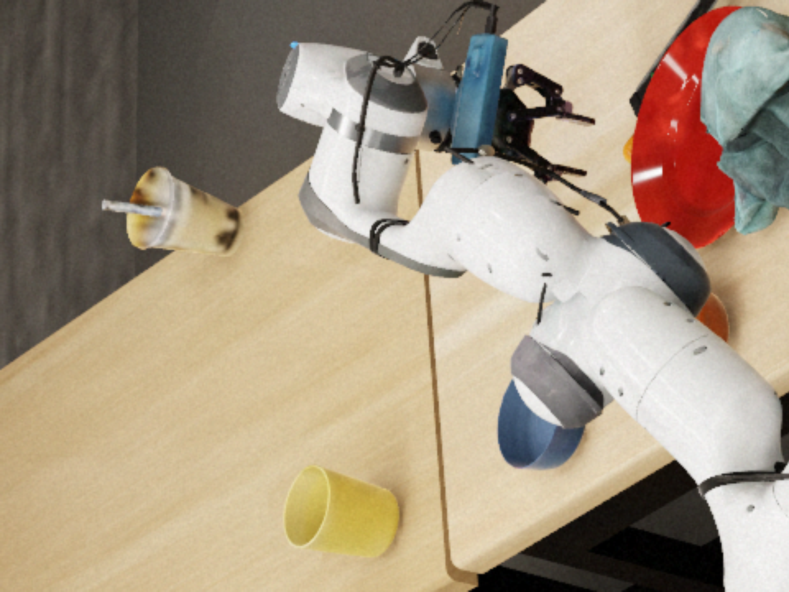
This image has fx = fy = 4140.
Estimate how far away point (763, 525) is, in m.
3.755
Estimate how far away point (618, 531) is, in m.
4.549
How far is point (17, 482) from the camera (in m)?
5.500
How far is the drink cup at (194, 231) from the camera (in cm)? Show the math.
Real span ≈ 14.4 cm
Edges: (131, 196), (233, 253)
Apparent span = √((233 − 131)² + (253 − 196)²) = 117 px
Depth = focal length × real span / apparent span = 4140 × 14.4 / 117 = 509.5 cm
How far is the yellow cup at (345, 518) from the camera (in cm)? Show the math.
Real span ≈ 13.2 cm
Edges: (286, 499), (394, 535)
Apparent span = √((394 − 286)² + (535 − 499)²) = 114 px
Depth = focal length × real span / apparent span = 4140 × 13.2 / 114 = 479.4 cm
